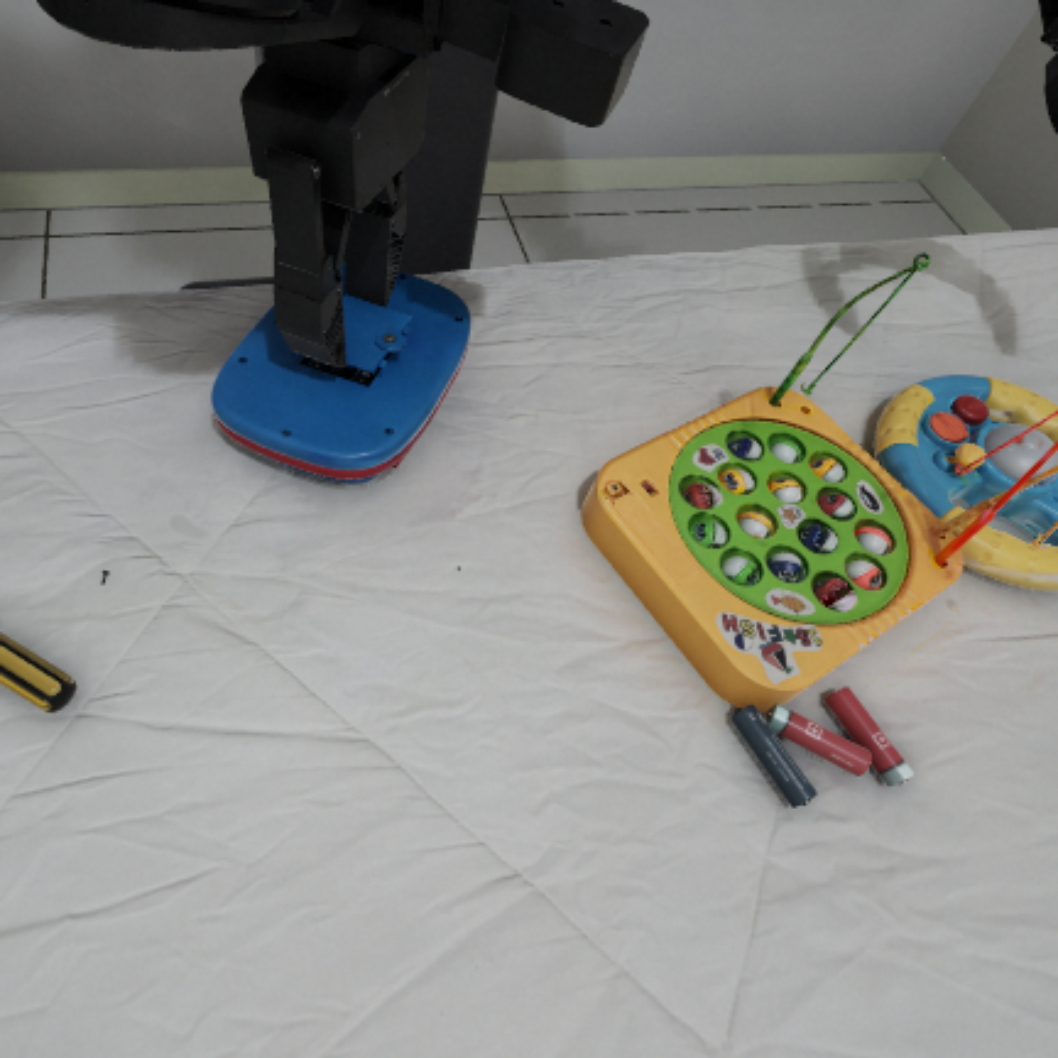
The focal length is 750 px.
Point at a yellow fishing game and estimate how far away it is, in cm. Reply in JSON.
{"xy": [789, 628], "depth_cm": 38.3}
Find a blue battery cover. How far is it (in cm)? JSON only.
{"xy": [371, 329], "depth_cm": 44.8}
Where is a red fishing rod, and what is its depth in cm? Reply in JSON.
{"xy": [949, 552], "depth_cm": 40.6}
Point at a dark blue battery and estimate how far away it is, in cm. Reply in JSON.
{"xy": [775, 753], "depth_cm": 36.3}
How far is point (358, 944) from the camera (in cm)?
31.4
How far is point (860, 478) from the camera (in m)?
0.44
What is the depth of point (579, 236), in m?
1.66
